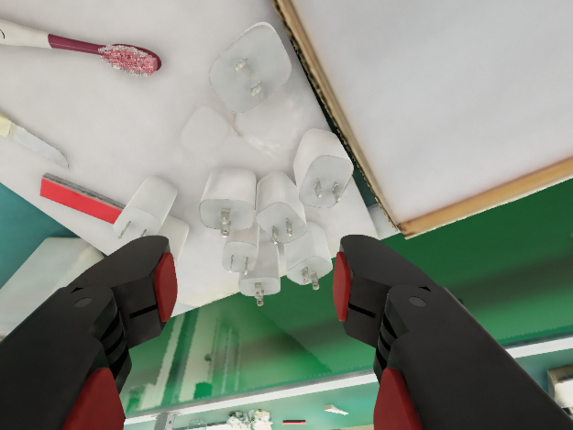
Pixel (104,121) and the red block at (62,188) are 0.081 m apart.
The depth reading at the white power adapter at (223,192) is 0.178 m.
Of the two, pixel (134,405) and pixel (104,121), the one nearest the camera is pixel (104,121).
